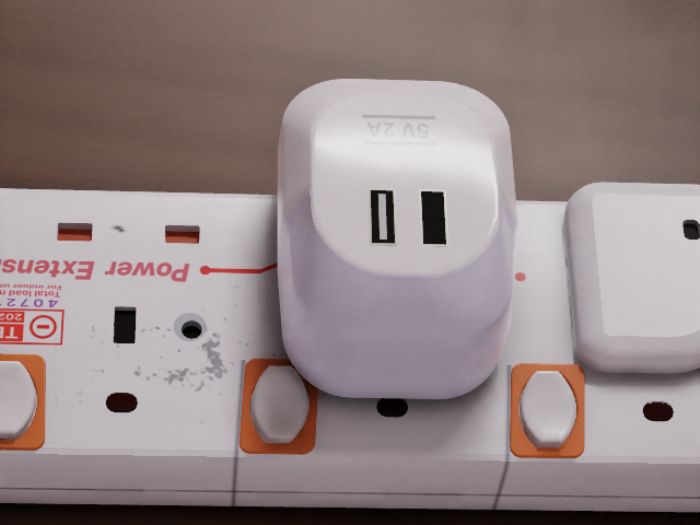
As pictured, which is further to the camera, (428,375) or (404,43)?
(404,43)

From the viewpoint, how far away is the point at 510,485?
432 millimetres

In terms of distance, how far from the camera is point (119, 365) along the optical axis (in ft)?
1.401

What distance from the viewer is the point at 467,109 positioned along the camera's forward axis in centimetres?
42.7

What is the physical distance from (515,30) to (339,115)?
10.2 centimetres

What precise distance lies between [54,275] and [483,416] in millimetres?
92

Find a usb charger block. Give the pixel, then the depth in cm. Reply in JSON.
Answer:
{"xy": [399, 171], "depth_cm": 41.5}

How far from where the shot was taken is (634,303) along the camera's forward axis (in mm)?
436

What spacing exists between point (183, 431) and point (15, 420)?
0.107 feet

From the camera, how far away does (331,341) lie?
40.8 cm

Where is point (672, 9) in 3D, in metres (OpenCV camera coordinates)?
(0.078, -0.062, 0.520)

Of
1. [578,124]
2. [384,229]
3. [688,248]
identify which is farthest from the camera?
[578,124]

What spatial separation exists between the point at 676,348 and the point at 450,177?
0.060 metres

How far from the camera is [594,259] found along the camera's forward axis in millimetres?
441

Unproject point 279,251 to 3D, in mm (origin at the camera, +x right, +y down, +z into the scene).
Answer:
(-14, -2, 428)

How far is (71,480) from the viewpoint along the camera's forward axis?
42.6cm

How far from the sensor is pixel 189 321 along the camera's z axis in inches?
17.05

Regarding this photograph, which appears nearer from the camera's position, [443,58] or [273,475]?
[273,475]
